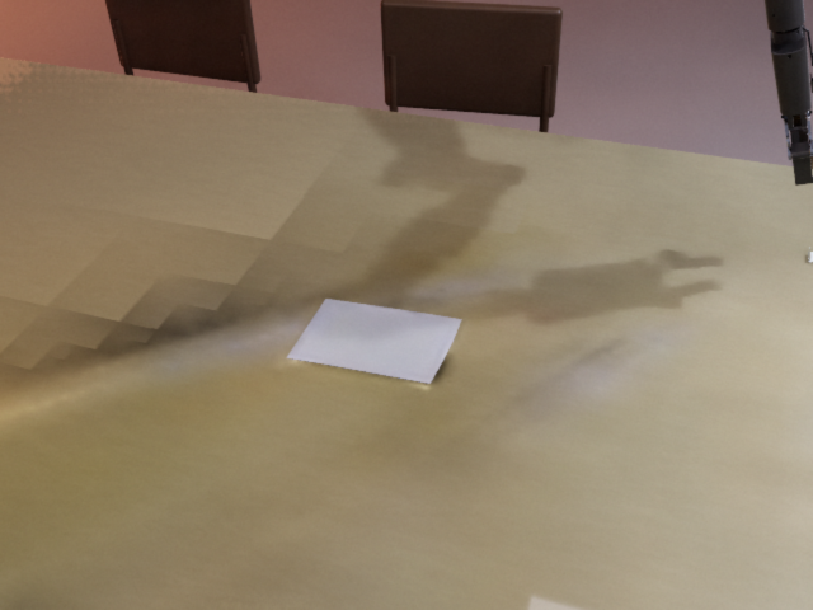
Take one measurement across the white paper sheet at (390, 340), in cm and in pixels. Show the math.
True span ≈ 21.2 cm
Edges: (307, 326), (447, 351)
Span in the image = √((447 − 307)² + (351 − 326)²) = 142 px
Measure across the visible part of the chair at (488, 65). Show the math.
True span ≈ 41.7 cm
Edges: (382, 60), (557, 69)
Span in the image = √((557 − 382)² + (69 − 60)²) = 175 px
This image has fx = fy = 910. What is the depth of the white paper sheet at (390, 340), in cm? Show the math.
Distance = focal length × true span ÷ span in the image = 910 × 21.2 ÷ 142 = 135.9 cm
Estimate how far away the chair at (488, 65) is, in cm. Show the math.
Distance = focal length × true span ÷ span in the image = 910 × 41.7 ÷ 175 = 216.8 cm
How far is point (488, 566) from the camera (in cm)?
100.8
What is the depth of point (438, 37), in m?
2.116
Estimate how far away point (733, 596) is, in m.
0.970
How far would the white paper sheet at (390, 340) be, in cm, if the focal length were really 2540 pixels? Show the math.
Distance = focal length × true span ÷ span in the image = 2540 × 21.2 ÷ 142 = 379.2 cm
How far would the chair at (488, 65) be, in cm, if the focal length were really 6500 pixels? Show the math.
Distance = focal length × true span ÷ span in the image = 6500 × 41.7 ÷ 175 = 1548.9 cm
